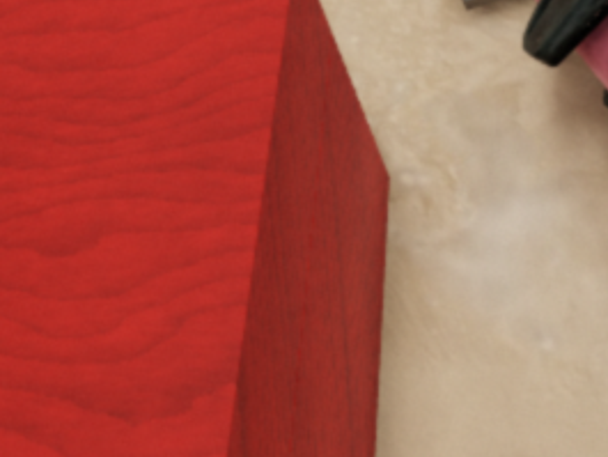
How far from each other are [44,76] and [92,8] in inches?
0.75

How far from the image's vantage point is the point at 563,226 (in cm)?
23.1

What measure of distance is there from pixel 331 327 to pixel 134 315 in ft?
0.175

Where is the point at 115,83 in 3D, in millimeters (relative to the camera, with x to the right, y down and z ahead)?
(-37, -28, 170)

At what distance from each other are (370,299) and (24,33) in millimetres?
103

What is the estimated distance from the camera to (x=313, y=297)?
0.173m

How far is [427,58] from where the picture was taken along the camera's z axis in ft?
0.880

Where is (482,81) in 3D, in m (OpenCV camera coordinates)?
(0.051, -0.043, 0.259)

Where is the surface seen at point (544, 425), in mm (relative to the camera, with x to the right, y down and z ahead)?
(54, 44, 210)

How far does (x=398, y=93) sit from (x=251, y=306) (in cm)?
14.1

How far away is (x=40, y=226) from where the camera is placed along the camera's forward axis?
158 mm

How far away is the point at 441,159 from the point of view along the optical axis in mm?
250

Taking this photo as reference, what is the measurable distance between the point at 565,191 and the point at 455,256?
33mm

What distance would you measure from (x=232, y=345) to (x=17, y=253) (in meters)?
0.048

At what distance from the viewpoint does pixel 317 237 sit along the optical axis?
17.8cm

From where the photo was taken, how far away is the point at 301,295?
16.6 centimetres

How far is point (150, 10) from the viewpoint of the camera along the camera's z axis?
0.581 ft

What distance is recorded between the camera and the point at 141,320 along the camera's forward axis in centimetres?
14.2
